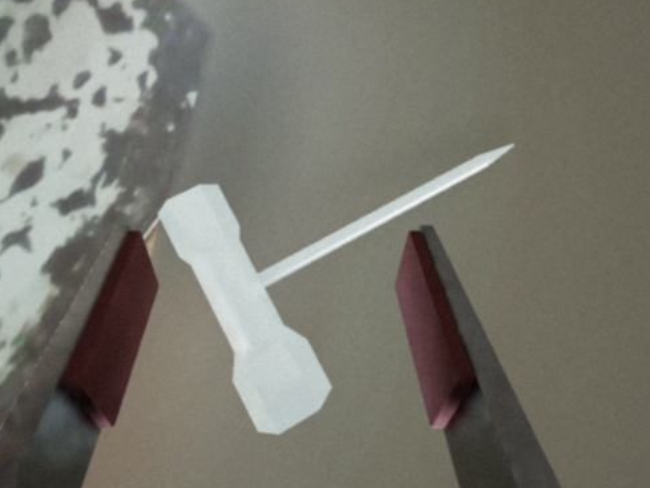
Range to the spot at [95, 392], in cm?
7.9 cm
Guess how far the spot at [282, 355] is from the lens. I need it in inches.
5.5 in
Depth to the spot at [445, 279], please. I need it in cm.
9.4 cm
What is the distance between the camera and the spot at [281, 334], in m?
0.146 m
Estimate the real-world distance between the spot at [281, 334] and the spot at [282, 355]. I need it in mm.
9 mm
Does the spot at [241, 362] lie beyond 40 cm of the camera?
no
